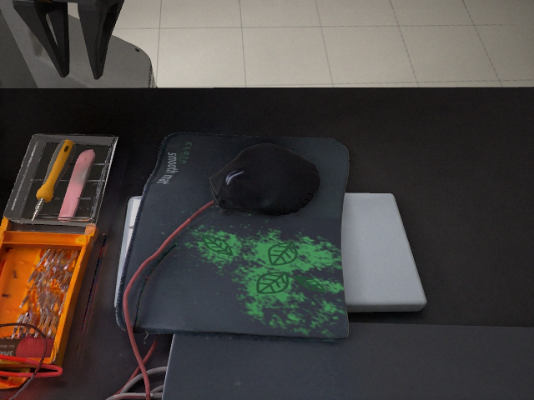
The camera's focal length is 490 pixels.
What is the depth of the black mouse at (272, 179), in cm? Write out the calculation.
True size: about 10.8 cm
Edge pixels: (217, 172), (319, 186)
Size in the image = sqrt((319 - 217)^2 + (186 - 172)^2) = 103 px
Distance = focal length * true size / size in the image = 490 * 10.8 / 103 = 51.4 cm
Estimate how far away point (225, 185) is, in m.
0.48
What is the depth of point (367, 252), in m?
0.48
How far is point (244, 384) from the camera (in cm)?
36.0
